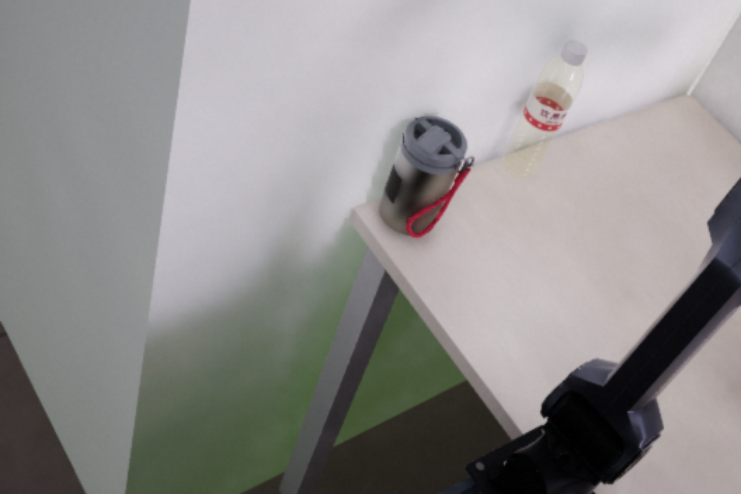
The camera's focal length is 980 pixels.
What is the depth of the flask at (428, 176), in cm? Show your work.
Real size ≈ 15.0 cm
Opposite edges: (408, 235), (448, 120)
Apparent size = sqrt((448 - 408)^2 + (235 - 120)^2) = 122 px
Distance from the camera = focal length * real size / apparent size = 980 * 15.0 / 122 = 120.5 cm
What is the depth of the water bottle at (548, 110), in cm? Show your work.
Real size ≈ 5.6 cm
Opposite edges: (527, 100), (565, 118)
Apparent size = sqrt((565 - 527)^2 + (118 - 100)^2) = 42 px
Distance from the camera = focal length * real size / apparent size = 980 * 5.6 / 42 = 130.7 cm
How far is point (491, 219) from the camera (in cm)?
131.3
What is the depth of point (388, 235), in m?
1.239
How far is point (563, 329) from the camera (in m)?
1.220
